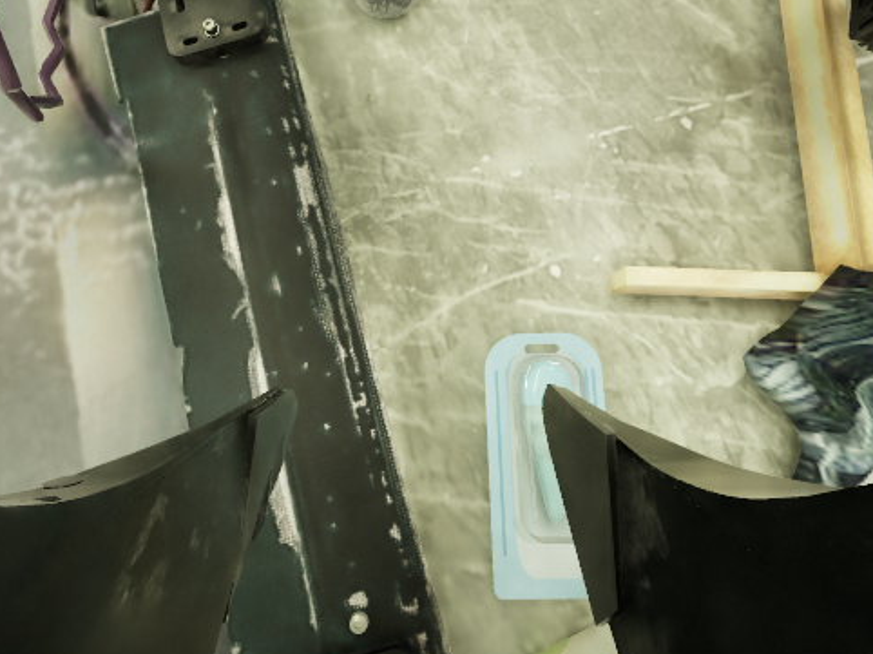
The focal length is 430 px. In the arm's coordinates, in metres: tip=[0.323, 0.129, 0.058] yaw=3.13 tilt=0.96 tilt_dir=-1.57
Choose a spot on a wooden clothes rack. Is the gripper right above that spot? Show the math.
Wooden clothes rack: at (834, 209)
Where the gripper would land: (429, 378)
Offset right in the image ≈ 0.240 m
Offset up in the image ≈ 0.096 m
Image right, in the arm's axes = (cos(yaw), sin(yaw)) = (cos(3.13), sin(3.13)) = (-1.000, 0.012)
Image up, in the arm's axes = (-sin(yaw), cos(yaw)) = (-0.012, -1.000)
Move = offset right * image right + offset up * image up = 0.240 * (-1.000, 0.012) + 0.096 * (-0.012, -1.000) = (-0.241, -0.093) m
Target = tip + move = (0.323, 0.129) + (-0.241, -0.093) = (0.082, 0.036) m
Length of the move = sqrt((-0.241)^2 + (-0.093)^2) = 0.258 m
Lined up (within 0.02 m)? 0.258 >= 0.02, so no
